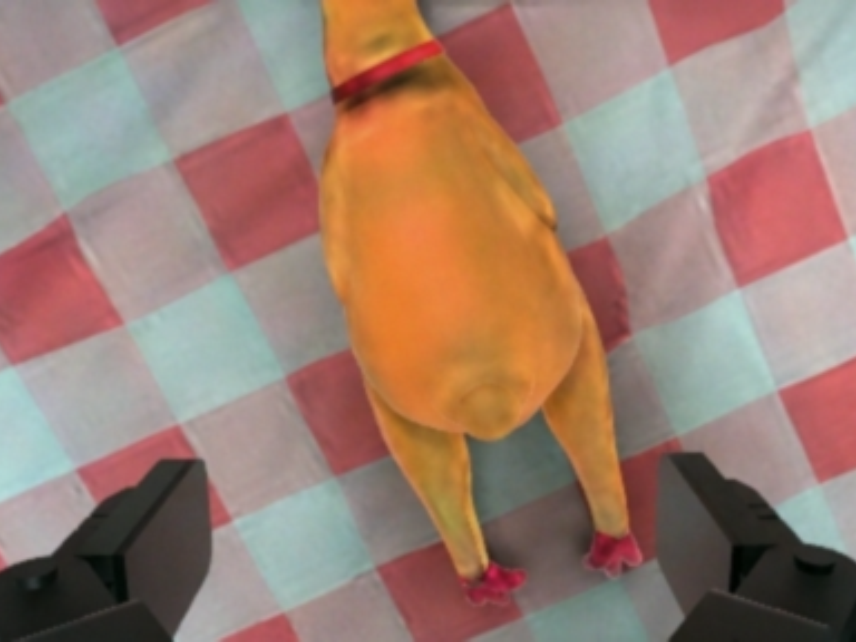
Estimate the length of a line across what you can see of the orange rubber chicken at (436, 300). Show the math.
Actual span: about 6.6 cm
Edges: (348, 331), (565, 256)
Span in the image = sqrt((565 - 348)^2 + (331 - 256)^2) = 230 px
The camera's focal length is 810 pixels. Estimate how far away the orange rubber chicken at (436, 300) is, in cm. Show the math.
Depth = focal length * actual span / span in the image = 810 * 6.6 / 230 = 23.2 cm
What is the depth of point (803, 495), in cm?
30.1
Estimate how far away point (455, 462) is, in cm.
26.3
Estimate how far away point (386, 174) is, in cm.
21.6
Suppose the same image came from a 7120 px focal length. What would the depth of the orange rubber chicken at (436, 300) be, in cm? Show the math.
Depth = focal length * actual span / span in the image = 7120 * 6.6 / 230 = 204.3 cm
